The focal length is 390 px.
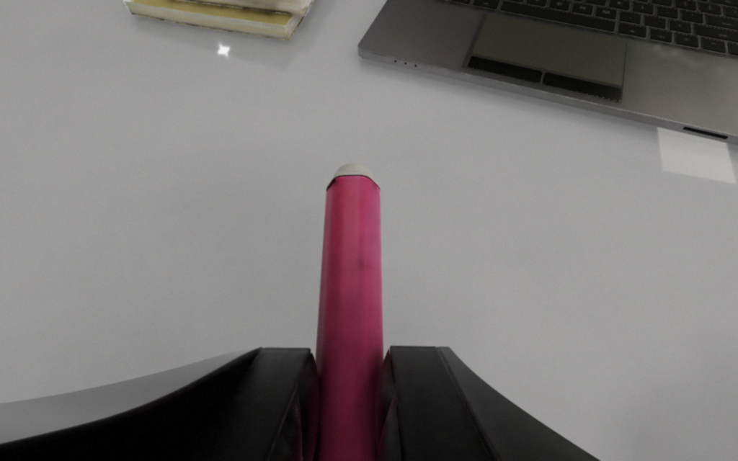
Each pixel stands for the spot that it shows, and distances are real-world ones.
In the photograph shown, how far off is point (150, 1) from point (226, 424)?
39.6cm

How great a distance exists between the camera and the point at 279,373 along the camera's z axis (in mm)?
67

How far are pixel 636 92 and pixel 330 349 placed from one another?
29.7cm

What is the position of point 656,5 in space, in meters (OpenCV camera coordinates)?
(0.237, -0.186, 0.325)

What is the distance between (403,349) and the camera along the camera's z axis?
7.9 centimetres

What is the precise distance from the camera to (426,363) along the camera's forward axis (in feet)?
0.235

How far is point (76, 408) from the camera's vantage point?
3.4 cm

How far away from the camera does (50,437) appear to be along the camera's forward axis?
2.5 cm

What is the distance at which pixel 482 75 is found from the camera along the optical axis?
283mm

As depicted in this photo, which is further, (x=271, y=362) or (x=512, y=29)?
(x=512, y=29)

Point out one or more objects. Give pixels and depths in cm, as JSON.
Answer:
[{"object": "book", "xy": [282, 25], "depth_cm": 31.5}]

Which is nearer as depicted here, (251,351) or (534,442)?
(534,442)

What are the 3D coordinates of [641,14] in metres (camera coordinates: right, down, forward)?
(0.221, -0.176, 0.319)

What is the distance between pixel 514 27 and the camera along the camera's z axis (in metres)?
0.311

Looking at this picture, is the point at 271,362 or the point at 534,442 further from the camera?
the point at 271,362

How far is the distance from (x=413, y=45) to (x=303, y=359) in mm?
288

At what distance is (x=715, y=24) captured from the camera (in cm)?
30.9

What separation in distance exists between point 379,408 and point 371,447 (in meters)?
0.013
